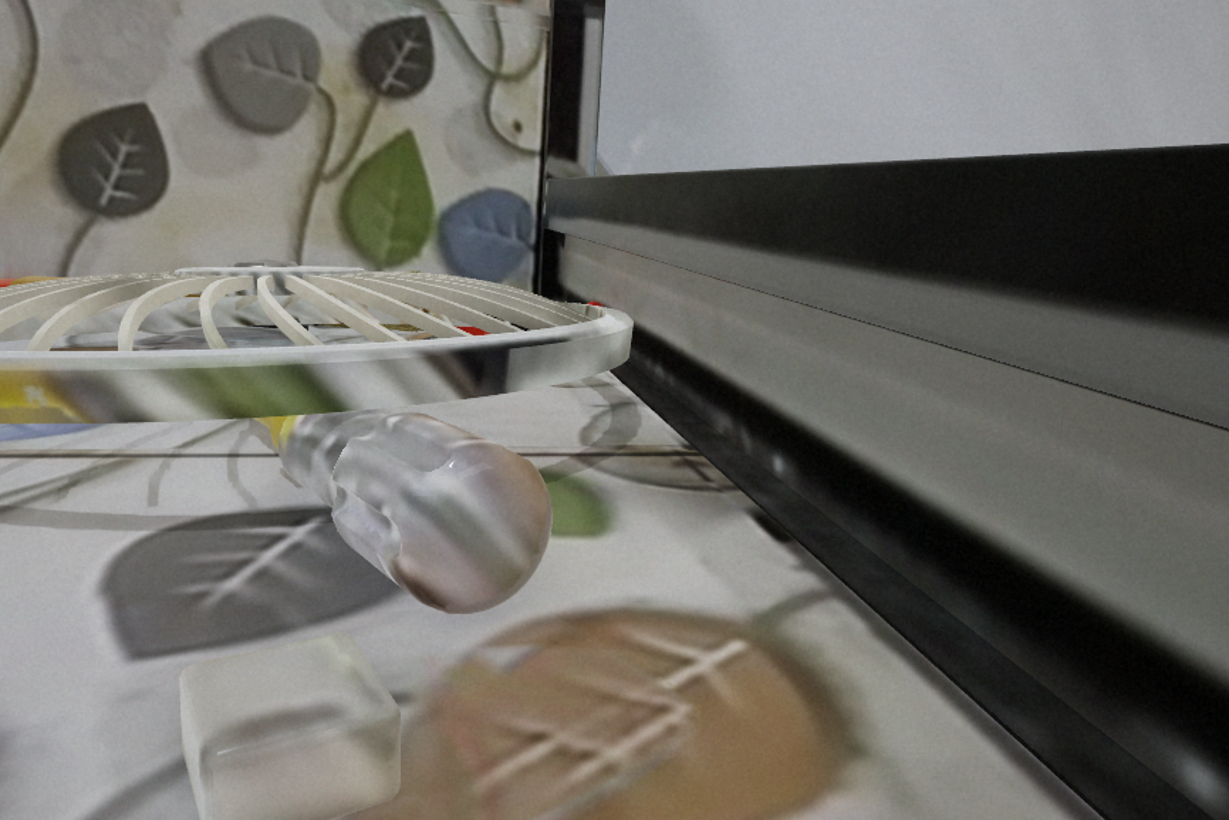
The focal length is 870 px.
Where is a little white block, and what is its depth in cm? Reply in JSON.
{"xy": [337, 726], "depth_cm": 7.6}
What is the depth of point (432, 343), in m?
0.15
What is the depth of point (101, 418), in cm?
13.5
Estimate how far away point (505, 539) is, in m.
0.12
